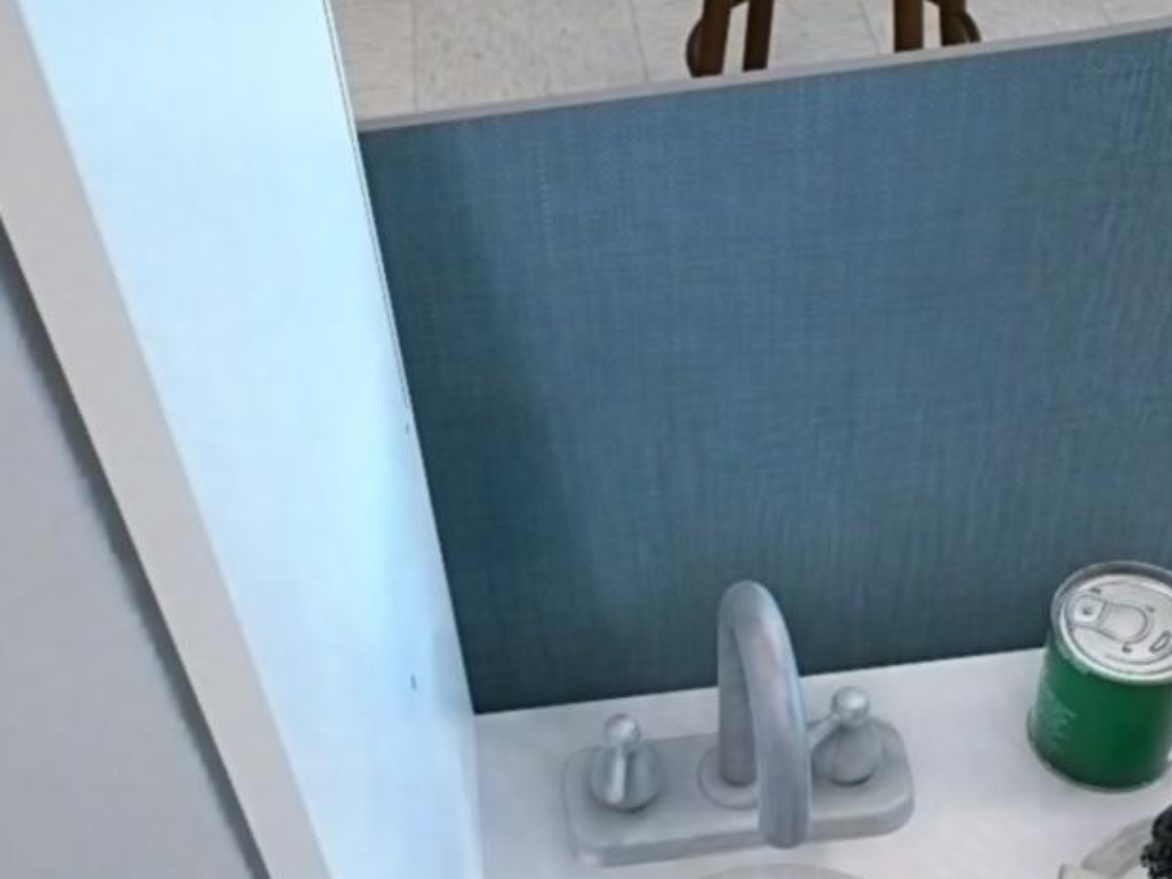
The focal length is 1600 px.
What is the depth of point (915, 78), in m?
0.563
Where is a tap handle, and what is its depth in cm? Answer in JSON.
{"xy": [619, 777], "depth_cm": 67.6}
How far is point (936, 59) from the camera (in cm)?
55.7
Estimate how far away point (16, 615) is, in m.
0.259
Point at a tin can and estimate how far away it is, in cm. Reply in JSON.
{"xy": [1091, 690], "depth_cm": 67.4}
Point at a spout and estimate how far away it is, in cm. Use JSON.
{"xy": [770, 689], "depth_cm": 57.0}
